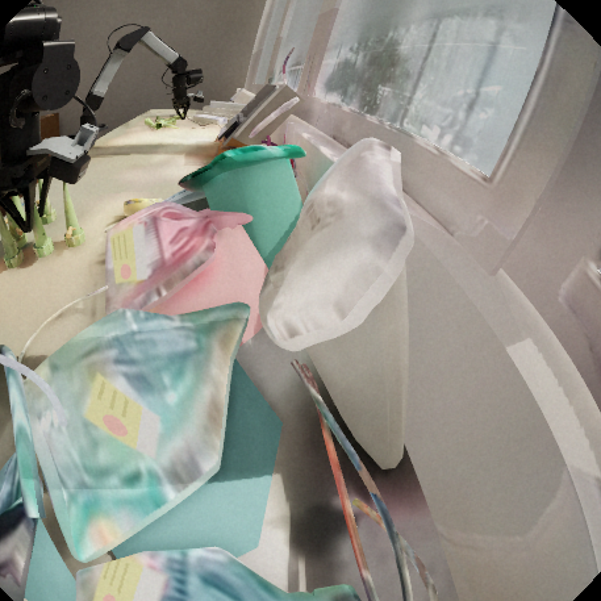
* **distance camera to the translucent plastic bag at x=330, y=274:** 0.141 meters
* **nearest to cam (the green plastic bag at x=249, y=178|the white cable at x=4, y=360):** the white cable
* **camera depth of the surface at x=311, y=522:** 0.161 meters
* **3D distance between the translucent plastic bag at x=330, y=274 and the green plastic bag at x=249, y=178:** 0.214 meters
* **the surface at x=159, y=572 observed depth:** 0.092 meters
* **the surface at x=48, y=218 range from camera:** 0.309 meters
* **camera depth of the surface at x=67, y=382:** 0.162 meters
